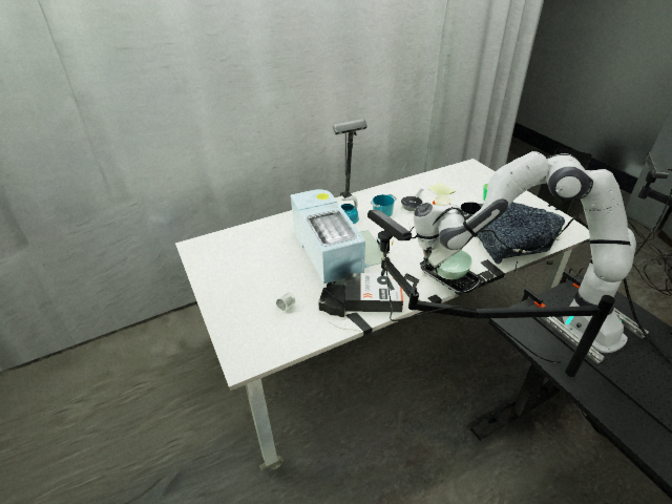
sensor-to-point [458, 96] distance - 2.9 metres.
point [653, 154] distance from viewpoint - 1.7 metres.
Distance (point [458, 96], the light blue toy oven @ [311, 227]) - 1.6 metres.
